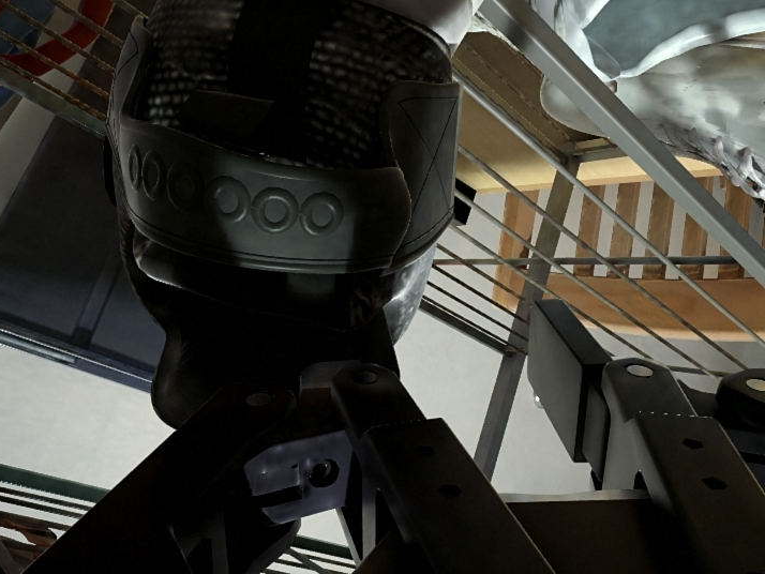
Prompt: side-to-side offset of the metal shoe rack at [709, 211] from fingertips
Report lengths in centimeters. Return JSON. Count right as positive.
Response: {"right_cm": 11.1}

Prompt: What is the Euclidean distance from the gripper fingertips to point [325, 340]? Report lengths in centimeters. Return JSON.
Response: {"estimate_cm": 8.4}

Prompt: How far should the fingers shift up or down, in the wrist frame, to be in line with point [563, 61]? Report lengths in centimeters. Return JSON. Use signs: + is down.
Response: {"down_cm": -6.3}

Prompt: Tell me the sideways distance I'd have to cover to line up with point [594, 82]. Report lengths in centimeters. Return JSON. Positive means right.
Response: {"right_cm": 5.2}

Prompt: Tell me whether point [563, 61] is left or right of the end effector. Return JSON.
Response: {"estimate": "right"}

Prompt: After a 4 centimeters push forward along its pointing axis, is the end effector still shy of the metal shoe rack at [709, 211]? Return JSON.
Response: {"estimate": true}

